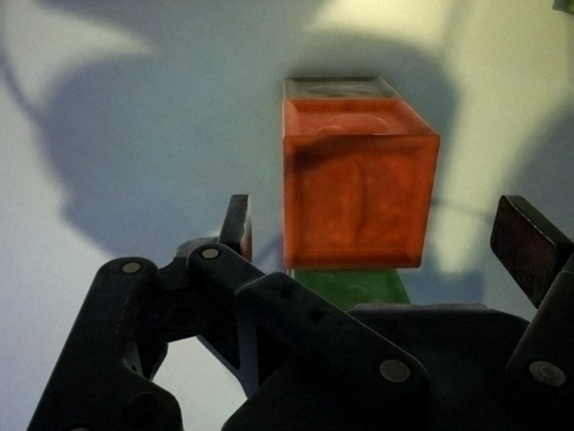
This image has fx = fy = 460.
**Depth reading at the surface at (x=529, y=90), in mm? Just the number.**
254

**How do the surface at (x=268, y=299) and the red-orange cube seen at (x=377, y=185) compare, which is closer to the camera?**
surface at (x=268, y=299)

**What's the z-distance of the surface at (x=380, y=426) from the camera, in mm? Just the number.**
73

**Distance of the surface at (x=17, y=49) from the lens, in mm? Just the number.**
240

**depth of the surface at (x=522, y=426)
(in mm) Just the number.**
73

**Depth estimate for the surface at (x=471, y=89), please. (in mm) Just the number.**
253

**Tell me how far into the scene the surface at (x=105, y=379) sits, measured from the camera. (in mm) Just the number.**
78

